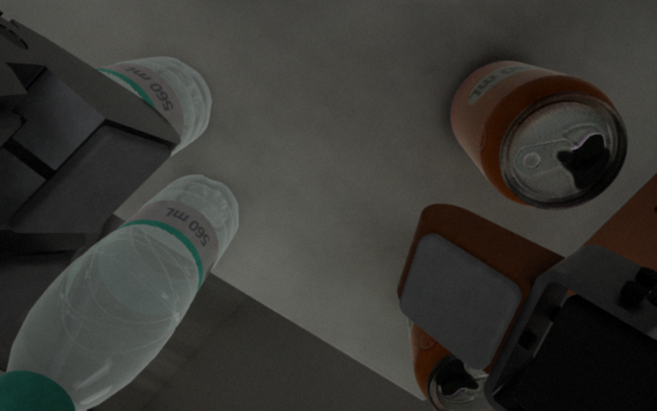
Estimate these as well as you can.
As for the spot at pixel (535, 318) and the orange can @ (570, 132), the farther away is the orange can @ (570, 132).
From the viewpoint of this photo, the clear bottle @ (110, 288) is 204mm away.
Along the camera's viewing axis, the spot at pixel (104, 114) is 80mm out.
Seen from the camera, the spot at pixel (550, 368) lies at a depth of 89mm.
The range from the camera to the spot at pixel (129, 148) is 87mm.
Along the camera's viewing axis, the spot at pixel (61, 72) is 79mm out.
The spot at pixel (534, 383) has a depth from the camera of 92mm.
